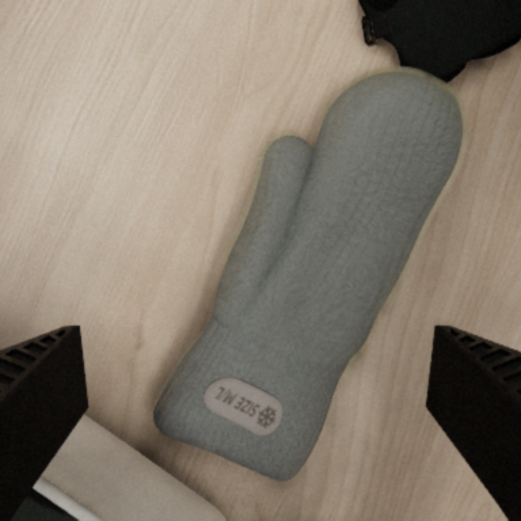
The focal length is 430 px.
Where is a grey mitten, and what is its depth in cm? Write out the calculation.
Location: (305, 307)
Endpoints: (213, 453), (406, 66)
Size in pixels = sqrt((406 - 213)^2 + (453 - 66)^2) = 432 px
True size: about 21.6 cm
Depth = focal length * true size / size in pixels = 430 * 21.6 / 432 = 21.5 cm
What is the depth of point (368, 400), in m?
0.246
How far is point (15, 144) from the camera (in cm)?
22.1
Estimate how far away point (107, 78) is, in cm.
22.8
